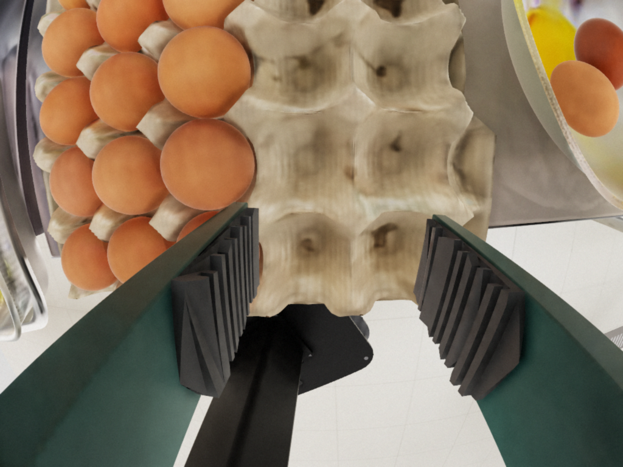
which direction should the robot hand go, and how much, to face the light brown egg at (574, 84) straight on
(Unit: mm) Format: JSON Positive means left and down.
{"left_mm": -143, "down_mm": -78}

How far do the fingertips need to slide left or right to match up with the brown egg at (210, 174)? (Unit: mm) Format: JSON Use signs: + is left.
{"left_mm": 52}

Needed: the hand-frame displacement taking the fingertips to the spot at pixel (97, 112). (Unit: mm) Format: JSON Positive means left and down and forward.
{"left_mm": 122, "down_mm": -53, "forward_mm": 54}

From the fingertips, how far forward (along the gripper axis) is the brown egg at (210, 174)? (Unit: mm) Format: JSON
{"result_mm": 44}

the 3d offset from hand to the spot at pixel (348, 137) in hand frame
(Unit: mm) Format: JSON Positive means left and down and forward.
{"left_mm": -8, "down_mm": -30, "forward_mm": 70}

Give the vertical distance between the gripper's pointing direction and the brown egg at (210, 174) in the hand-mounted camera view. (Unit: mm) Format: JSON Count down as positive.
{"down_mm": -16}

Is the spot at pixel (54, 216) on the left or right of the gripper as seen in the photo? Format: JSON
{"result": "left"}

